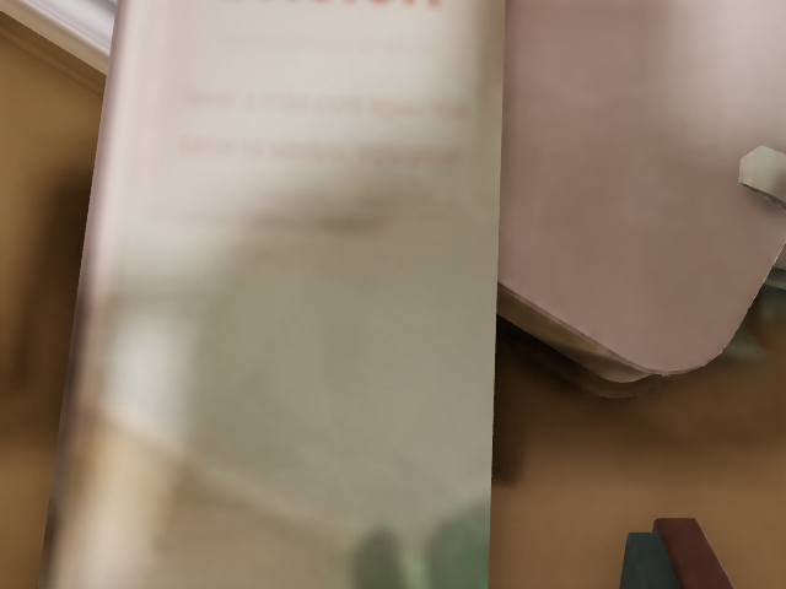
Prompt: Approach-axis distance from fingertips to pixel x=592, y=323, please.
1) 3.0 centimeters
2) 5.3 centimeters
3) 1.7 centimeters
4) 9.4 centimeters
Response: 3)

Prompt: Quick one: lateral offset from the jaws to pixel x=626, y=71?
1) right by 4.4 centimeters
2) left by 4.4 centimeters
Response: 1)

Prompt: up/down in my cam frame to face pixel x=592, y=323
1) down
2) up
Response: 2)

